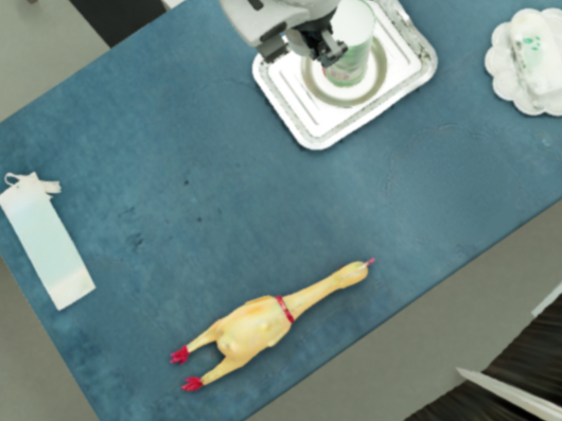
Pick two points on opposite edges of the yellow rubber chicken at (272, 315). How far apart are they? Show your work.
Real size ~ 6.2 cm
Edge pixels: (260, 297), (285, 334)
Size in pixels = sqrt((285 - 260)**2 + (334 - 297)**2) = 45 px
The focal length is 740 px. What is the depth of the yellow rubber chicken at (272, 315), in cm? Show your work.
Depth = focal length * real size / size in pixels = 740 * 6.2 / 45 = 102.0 cm
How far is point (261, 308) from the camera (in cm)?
104.9
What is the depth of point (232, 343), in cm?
102.8
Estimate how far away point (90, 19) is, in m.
1.377
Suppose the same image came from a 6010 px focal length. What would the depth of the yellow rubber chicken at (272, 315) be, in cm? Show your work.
Depth = focal length * real size / size in pixels = 6010 * 6.2 / 45 = 828.0 cm
